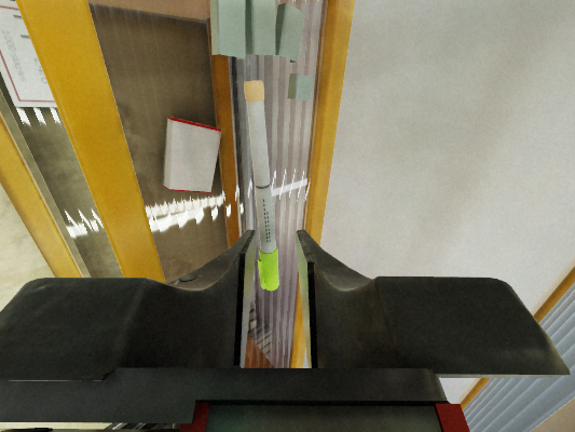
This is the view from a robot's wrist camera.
### What's the range from the camera to pixel (x=368, y=156)? Round it.
Roughly 23 centimetres

### What's the range from the camera to pixel (x=109, y=103)? Round it.
Roughly 8 centimetres

### What's the range from the camera to pixel (x=519, y=142)? Round it.
Roughly 15 centimetres

### What's the range from the camera to pixel (x=137, y=220)? Round it.
Roughly 10 centimetres

### What's the range from the camera to pixel (x=117, y=139)? Round it.
Roughly 8 centimetres

